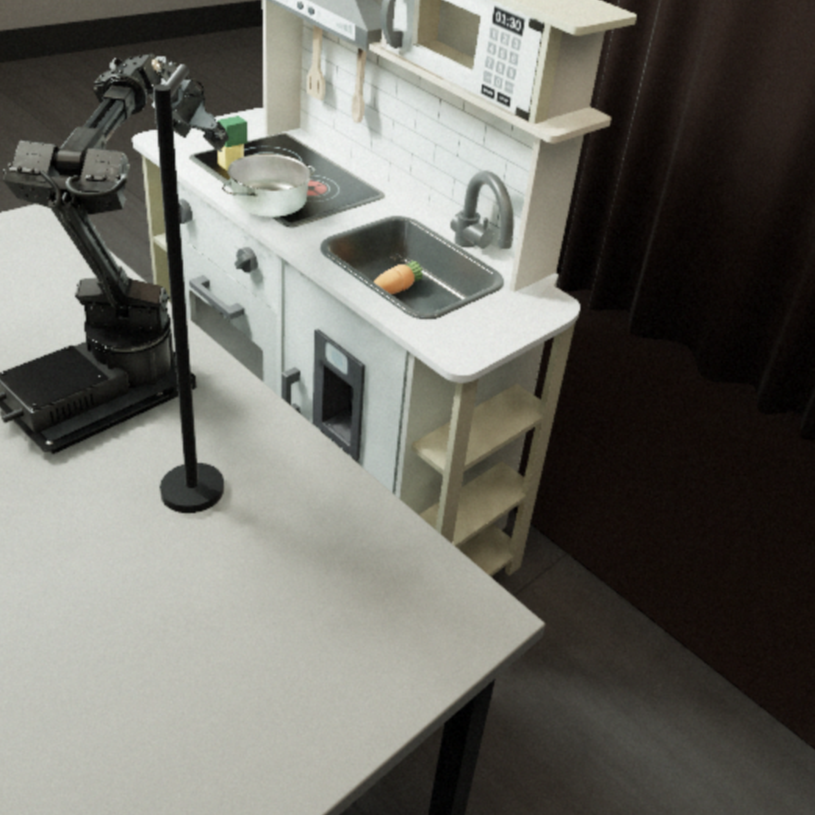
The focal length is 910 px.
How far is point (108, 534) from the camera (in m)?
0.99
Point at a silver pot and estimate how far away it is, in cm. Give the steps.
Location: (268, 179)
Edge pixels: (228, 173), (306, 195)
Size in the image = sqrt((306 - 228)^2 + (195 - 173)^2) = 81 px
True size ≈ 12.0 cm
Distance = focal length * true size / size in the image = 910 * 12.0 / 81 = 134.8 cm
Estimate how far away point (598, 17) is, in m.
1.08
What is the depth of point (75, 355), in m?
1.14
